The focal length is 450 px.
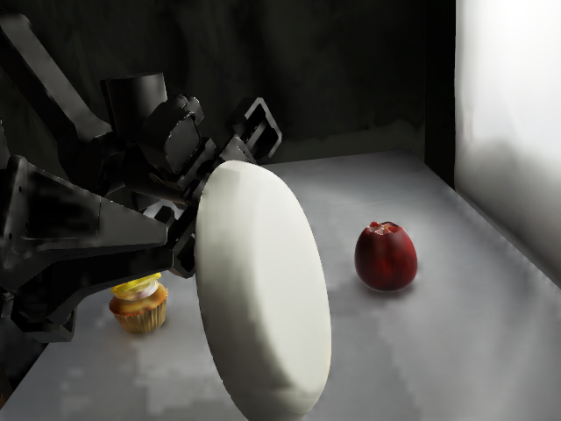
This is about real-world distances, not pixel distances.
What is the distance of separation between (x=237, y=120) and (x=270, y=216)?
16.6 cm

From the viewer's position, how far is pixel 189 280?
0.638 m

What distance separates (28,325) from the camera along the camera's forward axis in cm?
27.9

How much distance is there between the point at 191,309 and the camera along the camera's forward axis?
22.41 inches

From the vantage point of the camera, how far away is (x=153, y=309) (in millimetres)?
522

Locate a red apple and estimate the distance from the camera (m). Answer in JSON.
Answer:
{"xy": [392, 251], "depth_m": 0.520}

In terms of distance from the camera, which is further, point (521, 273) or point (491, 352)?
point (521, 273)

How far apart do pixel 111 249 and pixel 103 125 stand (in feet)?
1.118

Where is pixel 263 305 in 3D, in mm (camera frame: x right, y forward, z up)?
(-10, 262, -55)

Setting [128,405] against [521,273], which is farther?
[521,273]

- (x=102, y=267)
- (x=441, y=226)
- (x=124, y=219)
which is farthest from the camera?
(x=441, y=226)

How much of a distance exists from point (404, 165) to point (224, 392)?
71.2 centimetres

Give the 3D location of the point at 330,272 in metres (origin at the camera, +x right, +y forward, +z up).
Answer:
(0.067, 0.613, -0.084)

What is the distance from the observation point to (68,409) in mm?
434

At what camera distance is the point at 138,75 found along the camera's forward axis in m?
0.452

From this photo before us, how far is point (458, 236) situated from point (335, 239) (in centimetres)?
18.0

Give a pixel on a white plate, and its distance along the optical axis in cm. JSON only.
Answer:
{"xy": [288, 333], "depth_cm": 28.8}

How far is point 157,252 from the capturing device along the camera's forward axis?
27.1cm

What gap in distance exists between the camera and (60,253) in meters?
0.216
